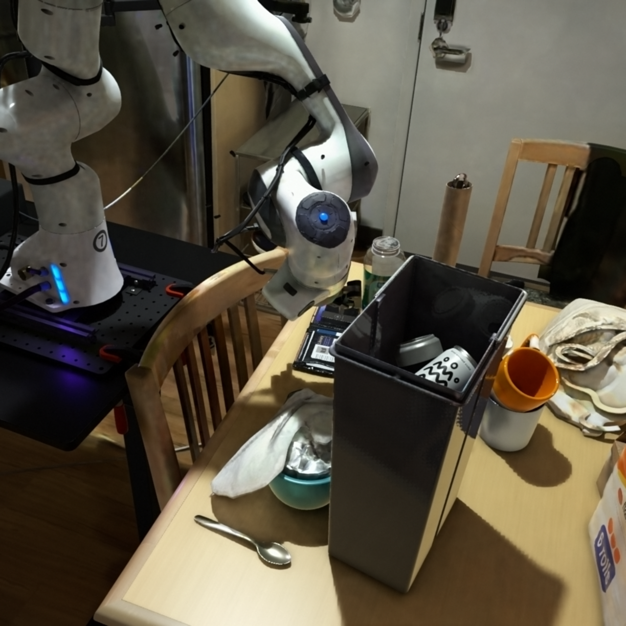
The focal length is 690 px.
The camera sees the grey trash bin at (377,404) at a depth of 716 mm.
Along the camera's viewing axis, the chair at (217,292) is 1241 mm out.
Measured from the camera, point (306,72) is 886 mm away.
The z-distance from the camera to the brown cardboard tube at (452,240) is 1223 mm.
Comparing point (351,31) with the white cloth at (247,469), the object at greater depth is point (351,31).
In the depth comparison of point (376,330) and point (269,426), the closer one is point (376,330).
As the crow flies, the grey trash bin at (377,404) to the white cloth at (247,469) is 276 mm.
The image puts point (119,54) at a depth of 2026 mm.
